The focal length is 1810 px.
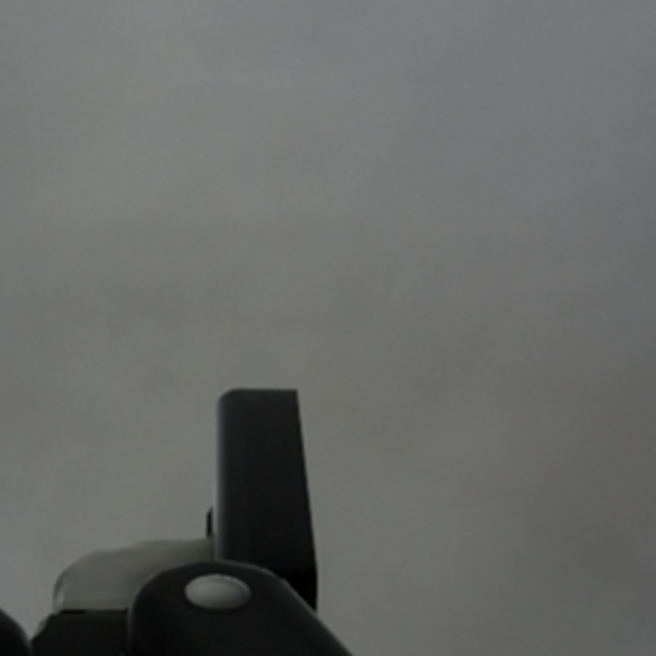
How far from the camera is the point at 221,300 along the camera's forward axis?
0.308m

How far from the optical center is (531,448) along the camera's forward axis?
0.320 m

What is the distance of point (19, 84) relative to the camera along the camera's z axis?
293 mm

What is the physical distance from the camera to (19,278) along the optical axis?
304 millimetres

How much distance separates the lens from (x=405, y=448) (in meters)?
0.319

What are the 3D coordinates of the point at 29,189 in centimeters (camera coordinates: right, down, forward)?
(-5.0, -2.3, 29.9)

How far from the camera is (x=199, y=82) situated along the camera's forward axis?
0.968ft

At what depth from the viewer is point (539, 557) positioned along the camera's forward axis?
12.89 inches

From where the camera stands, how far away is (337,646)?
116 mm

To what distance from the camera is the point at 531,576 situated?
329mm

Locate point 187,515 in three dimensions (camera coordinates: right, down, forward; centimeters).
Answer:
(-2.5, 3.3, 32.0)

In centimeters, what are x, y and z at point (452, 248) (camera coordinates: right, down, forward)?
(2.1, -1.3, 30.7)
